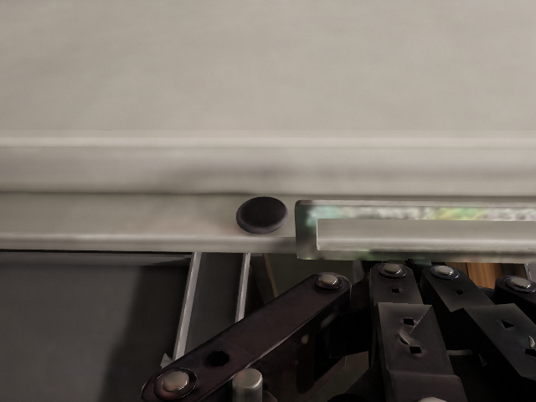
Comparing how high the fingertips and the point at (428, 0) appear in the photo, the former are lower.
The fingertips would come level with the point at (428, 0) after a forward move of 10.2 cm.
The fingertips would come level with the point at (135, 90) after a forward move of 1.8 cm.
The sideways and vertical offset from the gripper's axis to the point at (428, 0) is 3.6 cm to the right and 9.2 cm up.
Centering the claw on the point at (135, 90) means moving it 9.3 cm to the left and 5.5 cm up.
